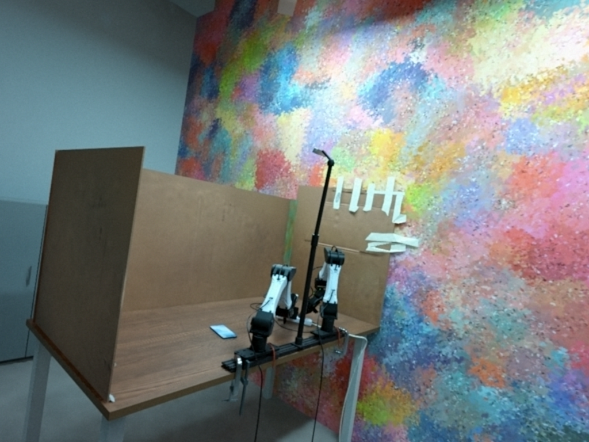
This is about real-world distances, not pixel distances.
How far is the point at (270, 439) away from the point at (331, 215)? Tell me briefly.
Best guess: 1.48 m.
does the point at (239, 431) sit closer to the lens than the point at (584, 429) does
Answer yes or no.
No.
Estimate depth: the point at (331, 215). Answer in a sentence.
That's 2.49 m.
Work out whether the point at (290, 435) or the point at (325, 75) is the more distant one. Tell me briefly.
Probably the point at (325, 75).
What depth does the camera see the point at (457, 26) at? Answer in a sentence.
The point at (457, 26) sits about 2.06 m away.
